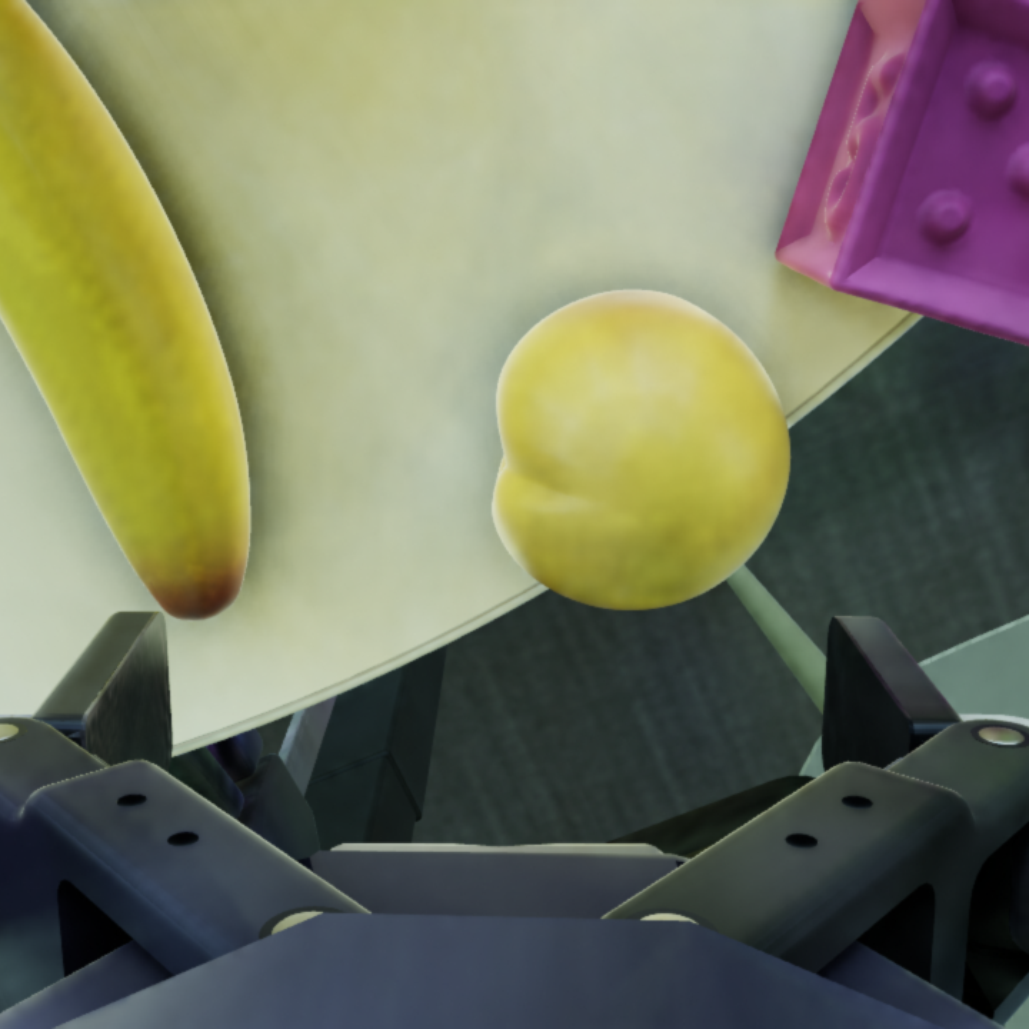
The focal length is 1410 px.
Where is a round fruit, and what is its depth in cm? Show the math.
Position in the image: (639, 509)
Edges: (636, 610), (648, 290)
Apparent span = sqrt((648 - 636)^2 + (610 - 290)^2) = 320 px
Physical span: about 6.1 cm
Distance from the camera = focal length * physical span / apparent span = 1410 * 6.1 / 320 = 26.9 cm
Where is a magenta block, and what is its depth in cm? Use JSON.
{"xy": [995, 162], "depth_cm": 24.2}
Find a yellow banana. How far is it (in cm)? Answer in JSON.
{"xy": [140, 307], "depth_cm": 26.5}
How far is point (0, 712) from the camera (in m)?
0.325
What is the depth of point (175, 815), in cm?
11.6
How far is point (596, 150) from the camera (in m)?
0.291
